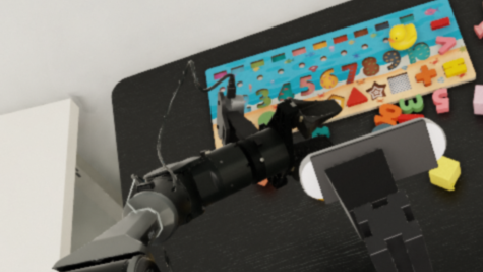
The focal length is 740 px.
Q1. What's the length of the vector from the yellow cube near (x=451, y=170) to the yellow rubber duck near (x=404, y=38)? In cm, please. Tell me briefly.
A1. Best guess: 26.4 cm.

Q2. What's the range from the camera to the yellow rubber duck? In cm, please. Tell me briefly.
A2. That's 123.0 cm.

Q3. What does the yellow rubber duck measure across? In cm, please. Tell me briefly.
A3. Best guess: 4.8 cm.

